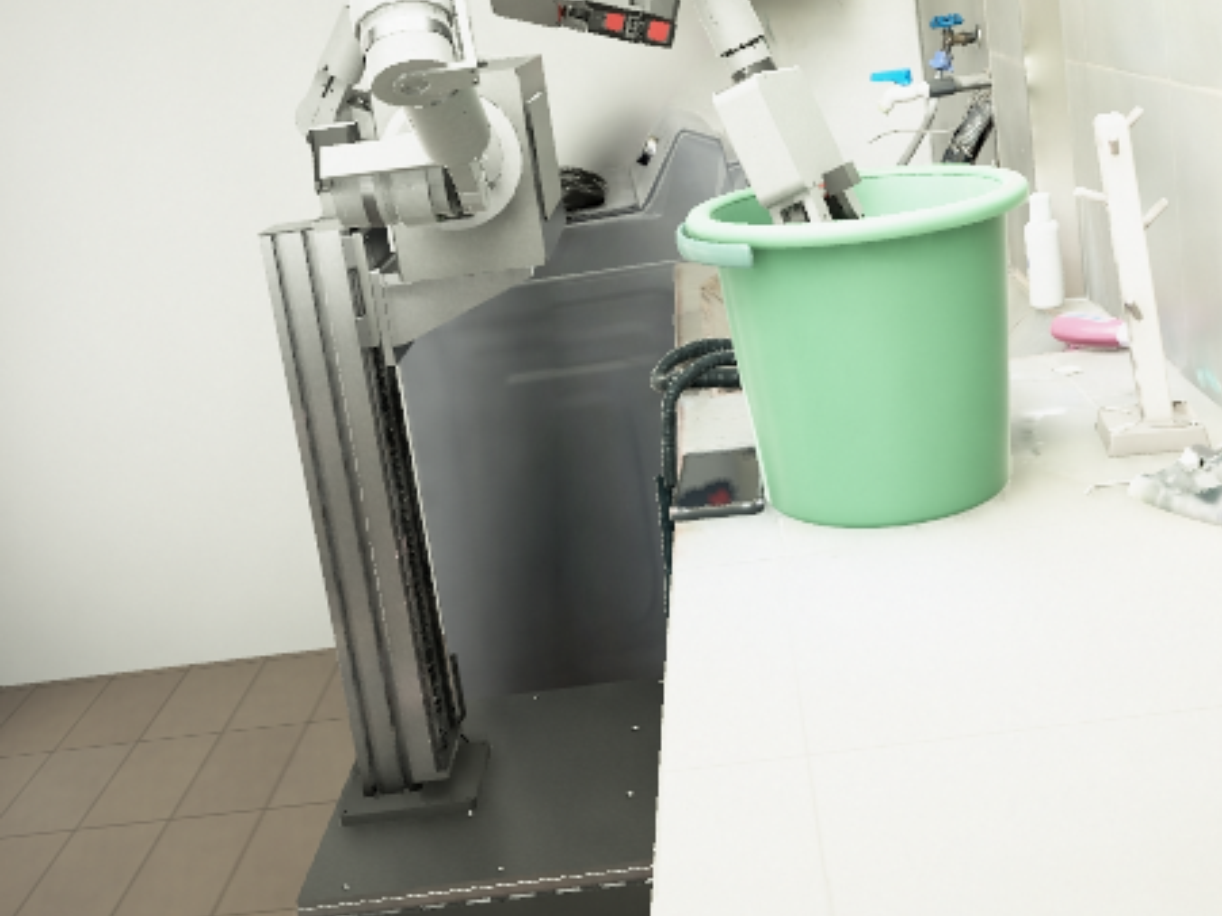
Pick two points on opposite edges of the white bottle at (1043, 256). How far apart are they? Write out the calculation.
True size: about 11.7 cm
Edges: (1041, 222), (1048, 308)
Size in the image = sqrt((1048 - 1041)^2 + (308 - 222)^2) = 86 px
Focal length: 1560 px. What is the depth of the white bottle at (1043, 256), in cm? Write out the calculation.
Depth = focal length * true size / size in the image = 1560 * 11.7 / 86 = 212.2 cm
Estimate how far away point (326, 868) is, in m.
2.031
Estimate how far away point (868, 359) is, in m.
1.340
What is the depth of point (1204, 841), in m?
0.865
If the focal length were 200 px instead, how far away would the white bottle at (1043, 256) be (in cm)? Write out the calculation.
Depth = focal length * true size / size in the image = 200 * 11.7 / 86 = 27.2 cm
